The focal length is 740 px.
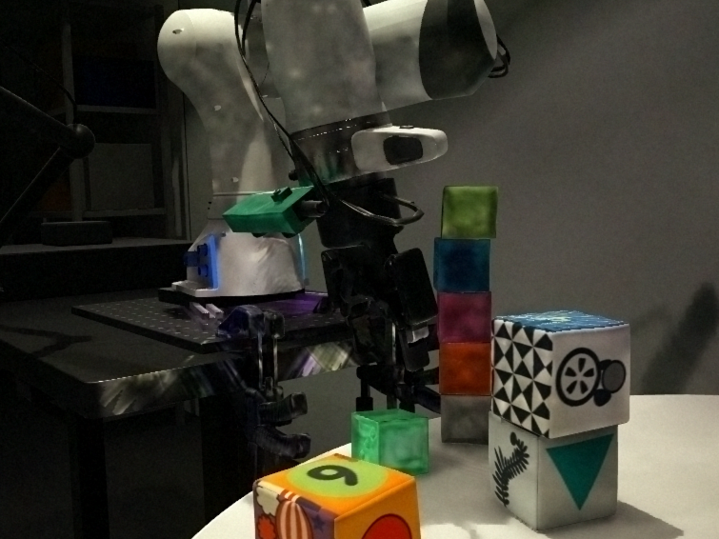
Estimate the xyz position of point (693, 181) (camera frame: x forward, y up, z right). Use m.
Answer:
(1.497, 0.179, 0.678)

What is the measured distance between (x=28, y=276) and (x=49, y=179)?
508 mm

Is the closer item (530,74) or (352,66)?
(352,66)

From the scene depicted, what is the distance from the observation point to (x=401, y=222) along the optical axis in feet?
1.794

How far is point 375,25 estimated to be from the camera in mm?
646

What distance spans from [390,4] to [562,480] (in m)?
0.424

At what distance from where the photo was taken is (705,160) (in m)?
1.475

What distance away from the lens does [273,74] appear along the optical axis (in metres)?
0.609

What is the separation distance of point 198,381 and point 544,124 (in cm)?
123.8

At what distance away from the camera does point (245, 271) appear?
1.004 metres

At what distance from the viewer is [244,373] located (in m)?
0.839

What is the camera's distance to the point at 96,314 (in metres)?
1.114

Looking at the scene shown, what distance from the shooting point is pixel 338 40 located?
581 mm

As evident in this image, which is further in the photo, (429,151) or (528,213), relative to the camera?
(528,213)

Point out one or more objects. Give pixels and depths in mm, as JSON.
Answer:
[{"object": "plush block", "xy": [555, 385], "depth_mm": 528}, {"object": "blue block", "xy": [456, 261], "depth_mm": 745}, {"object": "yellow green block", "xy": [457, 213], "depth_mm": 742}]

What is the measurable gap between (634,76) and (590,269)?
432 mm

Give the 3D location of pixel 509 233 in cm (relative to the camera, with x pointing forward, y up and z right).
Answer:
(187.6, 9.1, 38.0)

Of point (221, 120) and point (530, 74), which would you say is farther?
point (530, 74)
